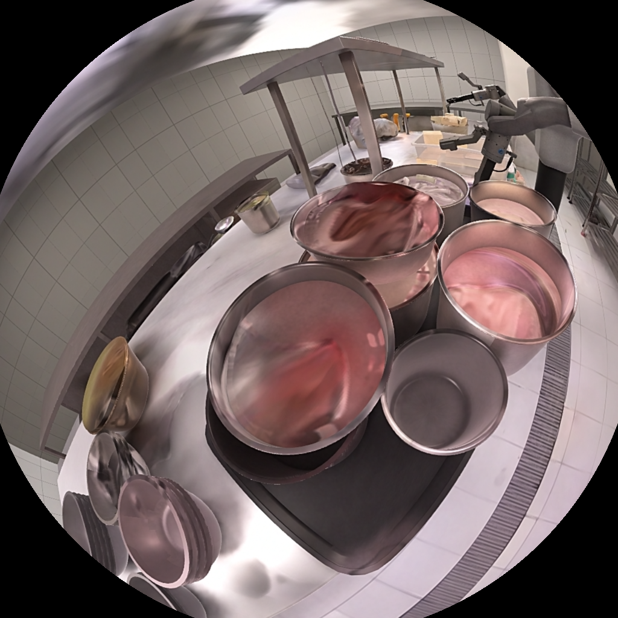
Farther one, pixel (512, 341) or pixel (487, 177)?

In terms of distance to the camera, between pixel (512, 341) and pixel (487, 177) the larger belongs to pixel (487, 177).

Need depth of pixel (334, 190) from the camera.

The distance between the lens and pixel (334, 190) is 0.35 metres.

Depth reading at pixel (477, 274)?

The camera depth at pixel (477, 274) is 0.26 metres.

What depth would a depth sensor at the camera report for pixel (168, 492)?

The depth of pixel (168, 492) is 0.20 metres.

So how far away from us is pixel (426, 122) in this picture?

From the lens, pixel (426, 122) is about 1.14 metres away.

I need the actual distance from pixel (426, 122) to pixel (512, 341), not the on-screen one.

Pixel (512, 341) lies at a distance from pixel (426, 122) of about 1.89 metres.

